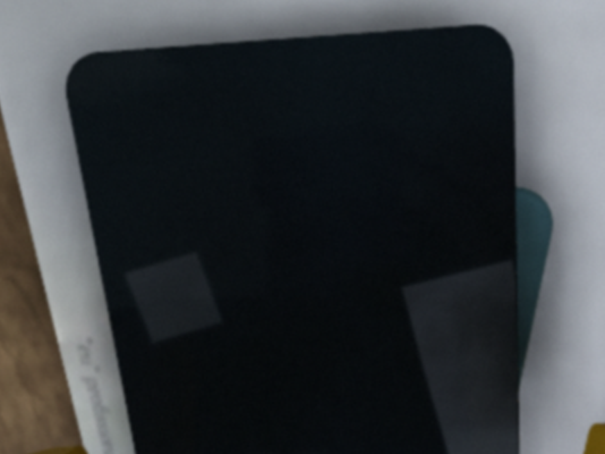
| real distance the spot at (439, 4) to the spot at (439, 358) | 2.9 inches. |
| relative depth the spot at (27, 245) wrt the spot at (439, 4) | 1.1 inches. |
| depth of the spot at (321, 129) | 3.7 inches. |
